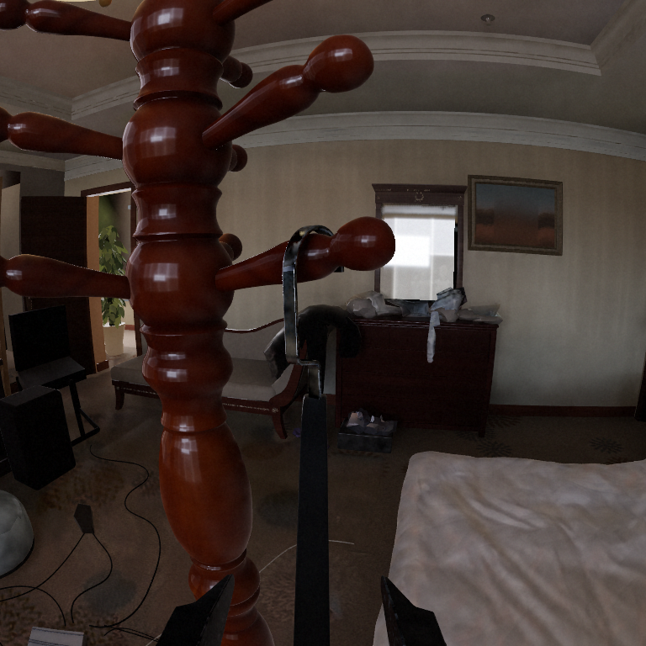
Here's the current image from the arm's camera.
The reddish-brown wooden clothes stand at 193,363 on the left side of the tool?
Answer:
yep
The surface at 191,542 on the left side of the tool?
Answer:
yep
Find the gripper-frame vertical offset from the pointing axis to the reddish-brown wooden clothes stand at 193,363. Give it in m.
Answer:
0.076 metres up
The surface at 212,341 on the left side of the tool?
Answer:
yep
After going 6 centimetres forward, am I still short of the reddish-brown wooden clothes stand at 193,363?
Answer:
yep
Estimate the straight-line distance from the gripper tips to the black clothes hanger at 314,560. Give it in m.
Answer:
0.009 metres
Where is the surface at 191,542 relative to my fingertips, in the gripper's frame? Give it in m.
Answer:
0.097 metres left / 0.070 metres down / 0.134 metres forward
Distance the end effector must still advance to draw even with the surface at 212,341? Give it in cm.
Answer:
12.1 centimetres
